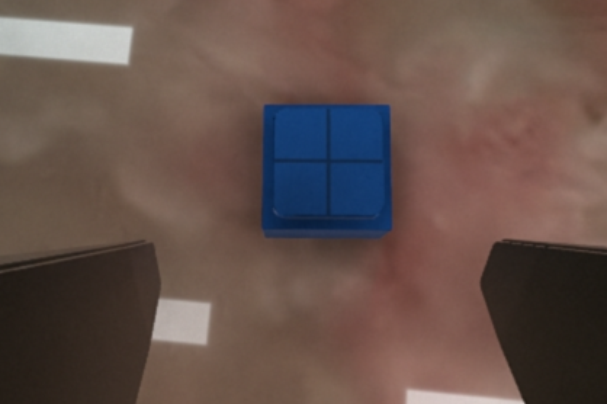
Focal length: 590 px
With the gripper as reference, pixel 411,58 sits to the right.
Along the tool axis, the blue toy brick at pixel 307,150 sits beyond the tool tip by 4.1 centimeters.
Only counting the approach direction, pixel 411,58 is forward of the fingertip plane by 8.1 centimeters.
